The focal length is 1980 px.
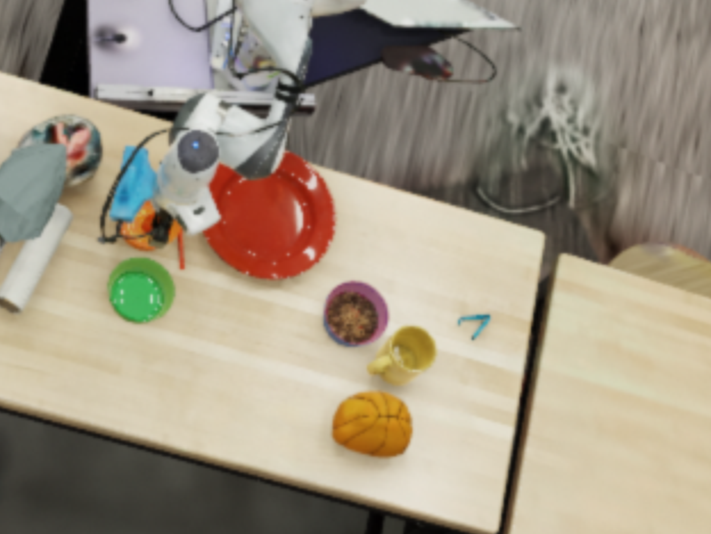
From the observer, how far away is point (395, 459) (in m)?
3.527

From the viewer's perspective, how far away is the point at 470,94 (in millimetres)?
4926

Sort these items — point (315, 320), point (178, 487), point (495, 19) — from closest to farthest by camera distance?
point (315, 320), point (495, 19), point (178, 487)

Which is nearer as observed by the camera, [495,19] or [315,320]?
[315,320]

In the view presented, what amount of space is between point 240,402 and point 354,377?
0.220m

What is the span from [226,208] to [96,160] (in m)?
0.268

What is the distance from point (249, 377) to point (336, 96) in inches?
57.68

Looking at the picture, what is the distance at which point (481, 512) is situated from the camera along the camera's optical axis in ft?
11.622

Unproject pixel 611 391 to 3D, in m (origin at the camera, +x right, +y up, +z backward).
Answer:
(0.474, -0.231, -3.697)

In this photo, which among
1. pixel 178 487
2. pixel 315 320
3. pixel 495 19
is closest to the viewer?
pixel 315 320

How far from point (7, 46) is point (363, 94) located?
0.869 meters

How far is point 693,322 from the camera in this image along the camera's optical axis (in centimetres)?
379.6

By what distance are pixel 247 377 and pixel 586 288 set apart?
2.280ft

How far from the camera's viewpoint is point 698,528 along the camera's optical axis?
11.979ft

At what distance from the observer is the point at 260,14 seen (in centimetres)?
319.1

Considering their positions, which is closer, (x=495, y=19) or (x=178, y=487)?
(x=495, y=19)

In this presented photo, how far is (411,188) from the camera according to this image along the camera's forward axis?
479.7cm

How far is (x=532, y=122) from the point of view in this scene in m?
4.948

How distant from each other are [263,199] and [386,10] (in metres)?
0.588

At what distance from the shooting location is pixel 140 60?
3.843m

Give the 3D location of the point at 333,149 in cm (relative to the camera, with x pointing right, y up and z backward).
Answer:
(-5.2, 28.2, -477.5)

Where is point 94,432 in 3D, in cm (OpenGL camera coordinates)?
(-46.1, -29.2, -346.9)
